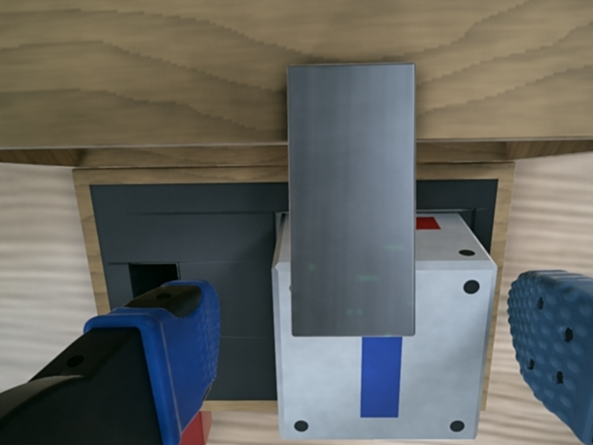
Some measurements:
Query: Is the gap between the camera and the point at (x=460, y=271) smaller than 0.2 meters?
Result: Yes
Query: Can you tell me whether the point at (x=433, y=421) or the point at (x=377, y=305) is closer to the camera? Use a full sentence.
Result: Measured from the camera, the closer of the point at (x=433, y=421) and the point at (x=377, y=305) is the point at (x=377, y=305).
Query: how far is the point at (x=433, y=421) from the point at (x=460, y=271) in real life
No need to be exact. Use a full sentence.
Result: As the crow flies, the point at (x=460, y=271) to the point at (x=433, y=421) is 0.04 meters.
Query: Please report the distance between the lens and the point at (x=28, y=419). No need to be exact. Use a full sentence.
Result: The range from the camera to the point at (x=28, y=419) is 0.07 meters.
Query: If I drew a straight line from the point at (x=502, y=353) to the point at (x=480, y=265), how long would it be? No need to be exact. Use a full sentence.
Result: The real-world distance between the point at (x=502, y=353) and the point at (x=480, y=265) is approximately 0.09 meters.
